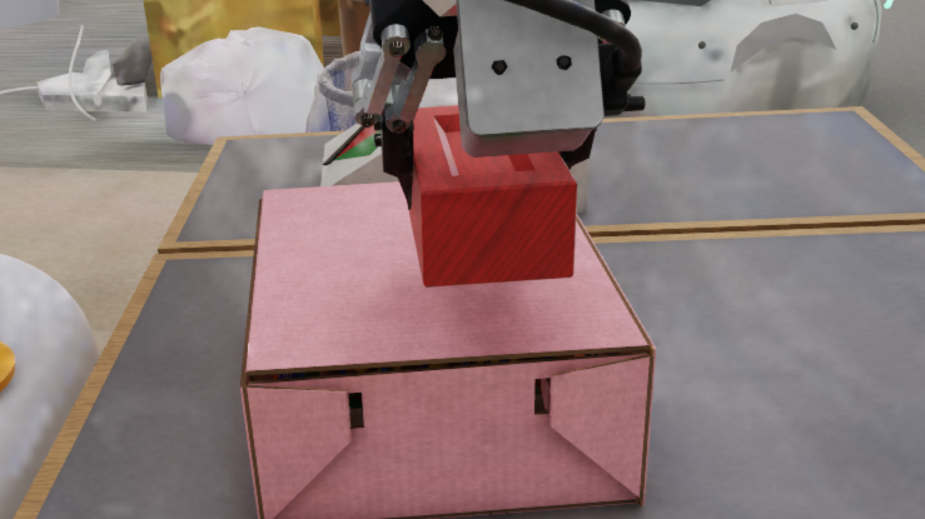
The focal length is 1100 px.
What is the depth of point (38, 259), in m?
1.475
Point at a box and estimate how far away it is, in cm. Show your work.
Position in the image: (560, 457)
Endpoints: (241, 364), (646, 333)
Span in pixels = √((646 − 241)² + (364 − 333)²) = 406 px
Actual span ≈ 18.3 cm
Depth = focal length × actual span / span in pixels = 1100 × 18.3 / 406 = 49.6 cm
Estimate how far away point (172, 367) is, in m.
0.682
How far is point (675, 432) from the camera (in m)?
0.583
